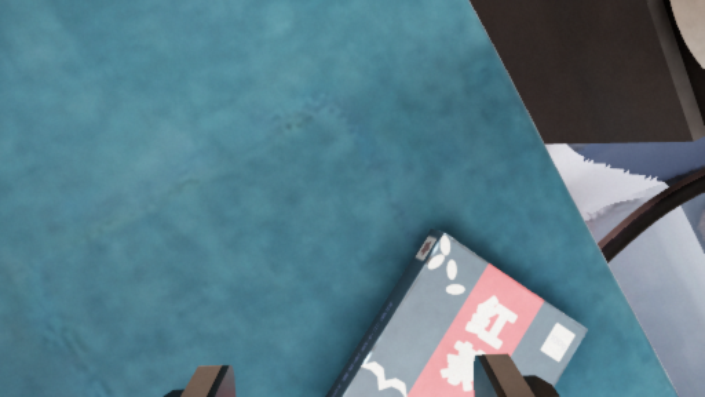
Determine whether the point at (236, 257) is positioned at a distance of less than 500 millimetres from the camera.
Yes
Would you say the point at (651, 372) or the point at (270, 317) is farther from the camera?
The point at (651, 372)
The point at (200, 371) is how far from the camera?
145 millimetres
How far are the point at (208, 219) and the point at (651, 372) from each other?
259 millimetres
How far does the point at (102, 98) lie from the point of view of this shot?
320 millimetres
